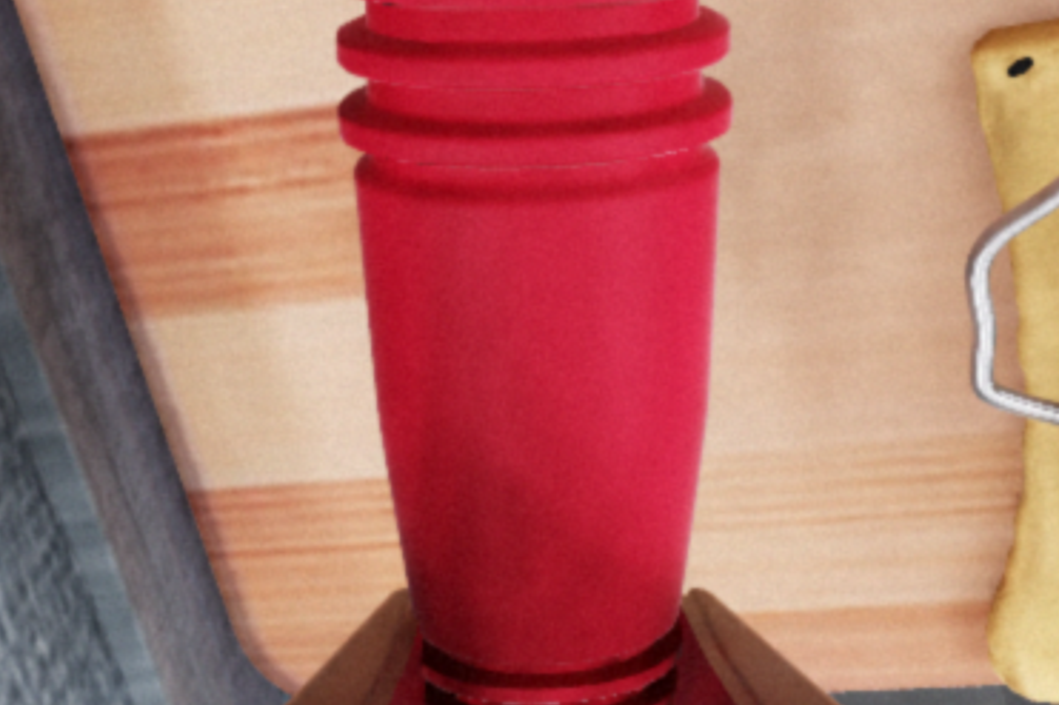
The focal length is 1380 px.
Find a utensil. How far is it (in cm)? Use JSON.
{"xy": [583, 72], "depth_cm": 7.8}
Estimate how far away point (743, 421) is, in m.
0.22
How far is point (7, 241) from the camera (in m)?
0.20
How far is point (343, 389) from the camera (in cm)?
22.3
